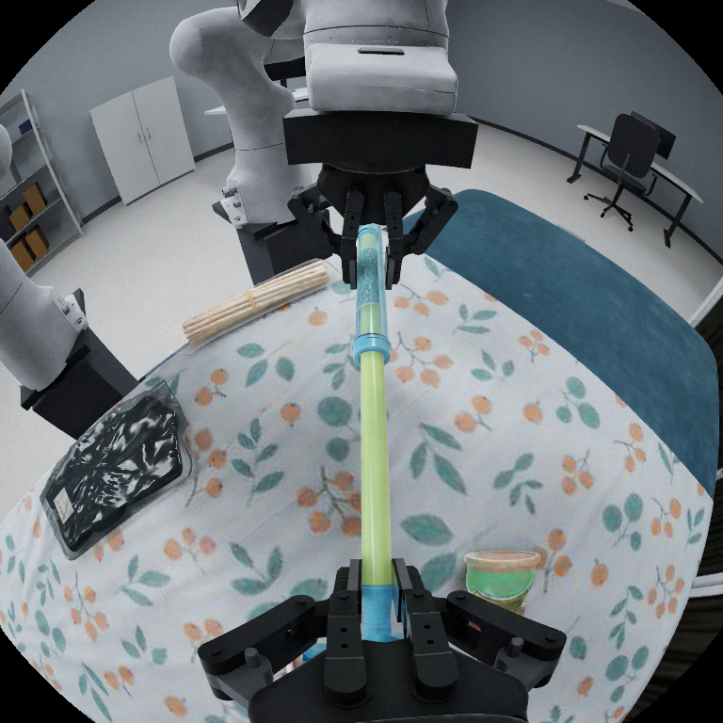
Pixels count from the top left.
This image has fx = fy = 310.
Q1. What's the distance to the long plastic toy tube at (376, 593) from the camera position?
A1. Approx. 13.6cm.

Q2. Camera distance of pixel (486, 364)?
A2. Approx. 33.3cm.

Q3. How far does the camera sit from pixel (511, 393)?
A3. Approx. 31.1cm.

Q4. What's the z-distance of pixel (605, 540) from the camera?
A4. Approx. 20.8cm.

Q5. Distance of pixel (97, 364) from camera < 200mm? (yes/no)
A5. No.

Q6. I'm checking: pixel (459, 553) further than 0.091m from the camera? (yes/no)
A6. Yes.

